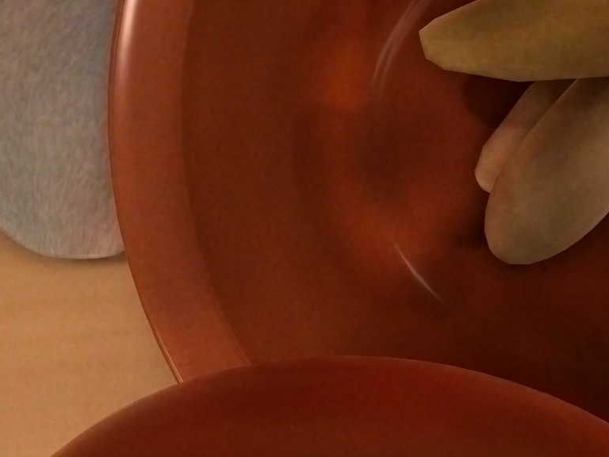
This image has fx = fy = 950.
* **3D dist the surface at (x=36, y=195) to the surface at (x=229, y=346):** 2.5 inches.
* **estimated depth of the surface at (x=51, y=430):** 7.6 inches.
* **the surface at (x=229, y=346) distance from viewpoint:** 5.6 inches.
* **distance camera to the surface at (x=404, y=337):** 6.7 inches.
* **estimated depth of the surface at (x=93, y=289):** 7.5 inches.
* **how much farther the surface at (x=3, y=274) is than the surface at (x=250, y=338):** 1.9 inches.
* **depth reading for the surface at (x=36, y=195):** 7.2 inches.
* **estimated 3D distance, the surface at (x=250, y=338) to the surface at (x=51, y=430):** 2.7 inches.
